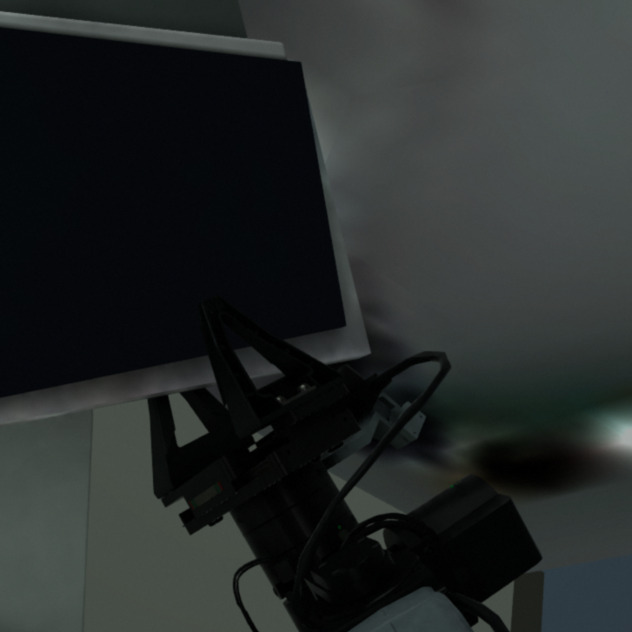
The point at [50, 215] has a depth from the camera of 20.8 inches.
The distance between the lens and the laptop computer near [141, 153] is 22.8 inches.
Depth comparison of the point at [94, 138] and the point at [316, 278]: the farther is the point at [316, 278].
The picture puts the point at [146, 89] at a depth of 23.3 inches.
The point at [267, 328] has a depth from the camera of 24.1 inches.
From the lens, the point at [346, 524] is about 21.0 inches away.
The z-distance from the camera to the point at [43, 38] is 21.7 inches.
